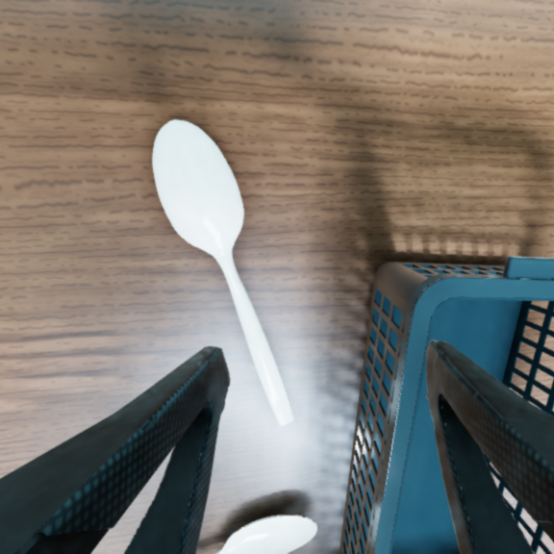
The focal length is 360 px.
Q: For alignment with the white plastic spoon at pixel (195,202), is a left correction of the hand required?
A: Yes
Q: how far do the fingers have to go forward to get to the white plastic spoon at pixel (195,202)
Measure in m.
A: Estimated 0.079m.
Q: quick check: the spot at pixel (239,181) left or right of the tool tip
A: From what I can see, left.
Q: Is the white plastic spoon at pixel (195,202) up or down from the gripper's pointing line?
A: It's up in the gripper's frame.
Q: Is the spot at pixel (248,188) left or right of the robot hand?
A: The answer is left.
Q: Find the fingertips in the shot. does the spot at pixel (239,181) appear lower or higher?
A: The spot at pixel (239,181) is higher in the shot.
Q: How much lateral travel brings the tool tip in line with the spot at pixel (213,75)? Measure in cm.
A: Around 5.0cm to the left.
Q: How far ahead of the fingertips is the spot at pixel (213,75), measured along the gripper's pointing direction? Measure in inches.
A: 4.2in or so.
